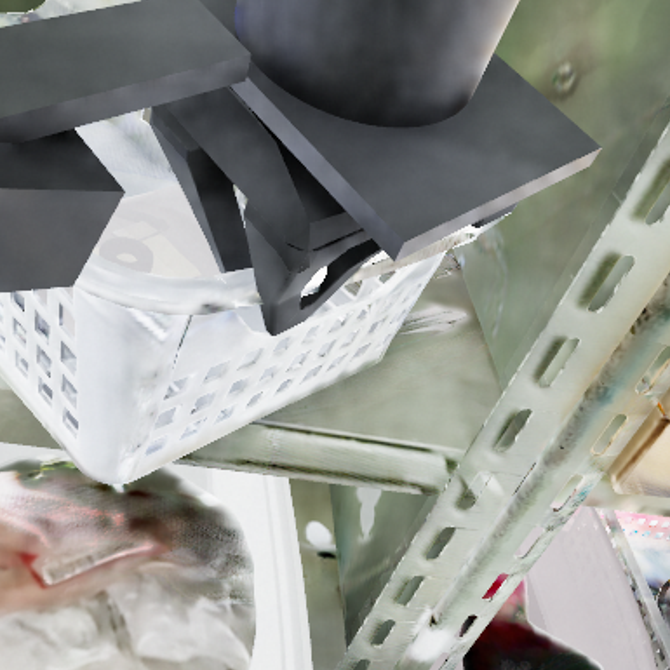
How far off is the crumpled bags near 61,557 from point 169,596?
6.9 centimetres
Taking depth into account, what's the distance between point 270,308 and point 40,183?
11.2 centimetres
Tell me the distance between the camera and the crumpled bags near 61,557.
49.5 centimetres
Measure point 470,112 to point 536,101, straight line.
2.0 centimetres
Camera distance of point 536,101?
19.2 centimetres
